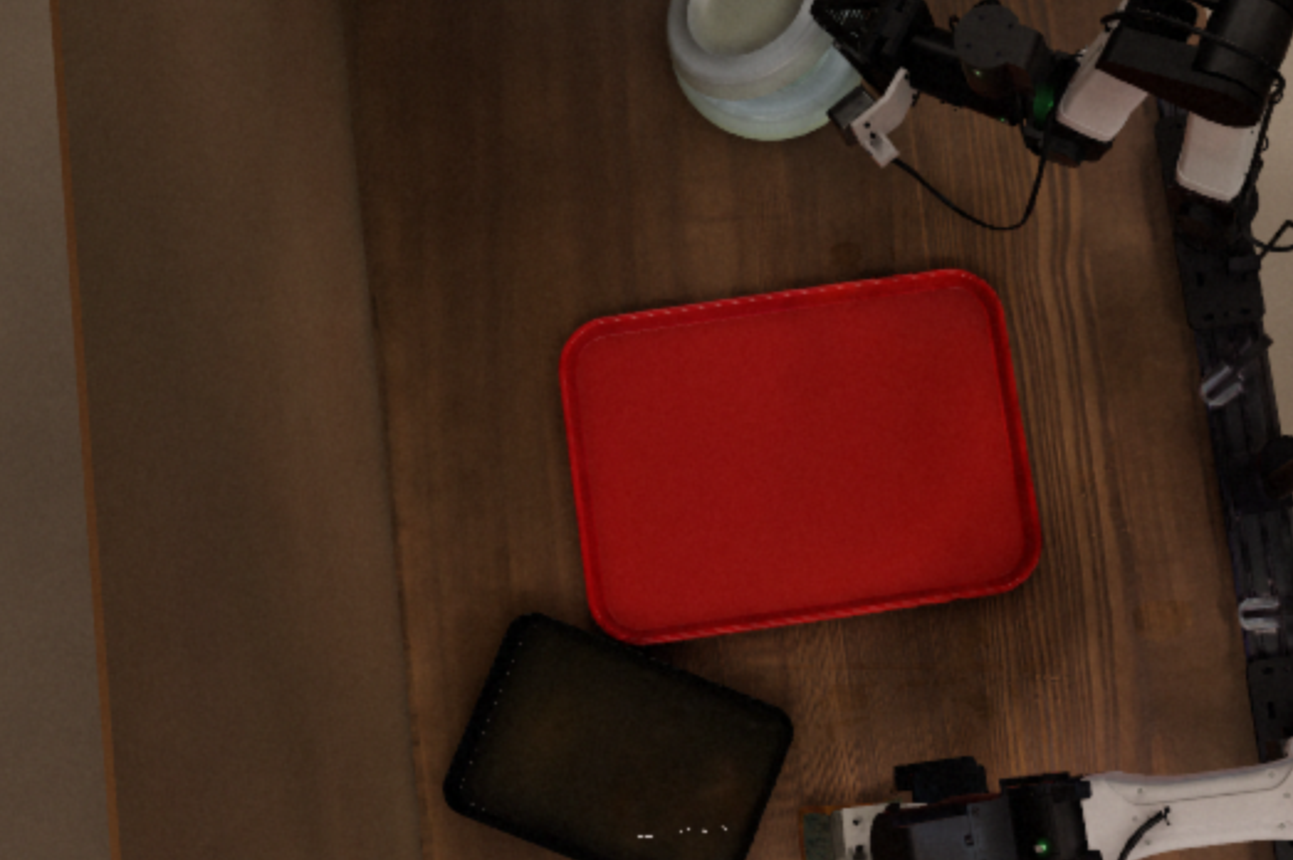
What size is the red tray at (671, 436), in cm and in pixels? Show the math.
True size ≈ 40.9 cm
Opposite edges: (573, 488), (1023, 424)
Size in pixels = √((1023 - 573)² + (488 - 424)²) = 455 px
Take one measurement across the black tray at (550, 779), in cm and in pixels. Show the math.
True size ≈ 26.6 cm
Opposite edges: (477, 704), (761, 817)
Size in pixels = √((761 - 477)² + (817 - 704)²) = 306 px
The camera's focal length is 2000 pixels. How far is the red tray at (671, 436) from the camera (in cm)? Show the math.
Distance = focal length × true size / size in pixels = 2000 × 40.9 / 455 = 179.8 cm
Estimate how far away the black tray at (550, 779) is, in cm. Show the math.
Distance = focal length × true size / size in pixels = 2000 × 26.6 / 306 = 173.9 cm
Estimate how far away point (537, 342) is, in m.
1.828
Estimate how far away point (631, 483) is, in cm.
180.4
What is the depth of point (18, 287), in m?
2.590
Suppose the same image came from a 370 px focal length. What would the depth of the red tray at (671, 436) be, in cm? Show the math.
Distance = focal length × true size / size in pixels = 370 × 40.9 / 455 = 33.3 cm
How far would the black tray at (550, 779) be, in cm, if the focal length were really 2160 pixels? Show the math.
Distance = focal length × true size / size in pixels = 2160 × 26.6 / 306 = 187.8 cm
